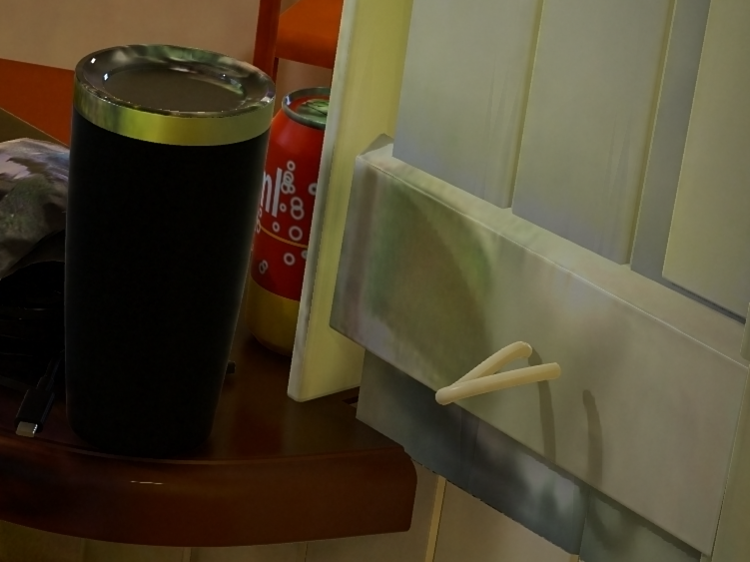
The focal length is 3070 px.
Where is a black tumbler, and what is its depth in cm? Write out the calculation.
Location: (179, 286)
Edges: (64, 262), (245, 280)
Apparent size = sqrt((245 - 64)**2 + (280 - 262)**2) = 182 px
True size ~ 8.1 cm
Depth = focal length * true size / apparent size = 3070 * 8.1 / 182 = 136.6 cm
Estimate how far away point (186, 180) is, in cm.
133.1
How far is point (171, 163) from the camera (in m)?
1.33
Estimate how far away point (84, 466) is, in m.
1.39
